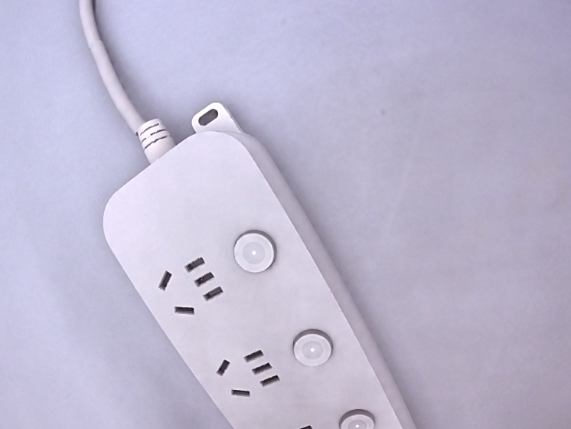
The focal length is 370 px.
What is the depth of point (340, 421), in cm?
13.7
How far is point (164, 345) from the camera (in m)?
0.183
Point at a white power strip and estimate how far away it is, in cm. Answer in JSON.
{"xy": [259, 257], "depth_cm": 12.4}
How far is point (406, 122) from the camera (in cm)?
12.8
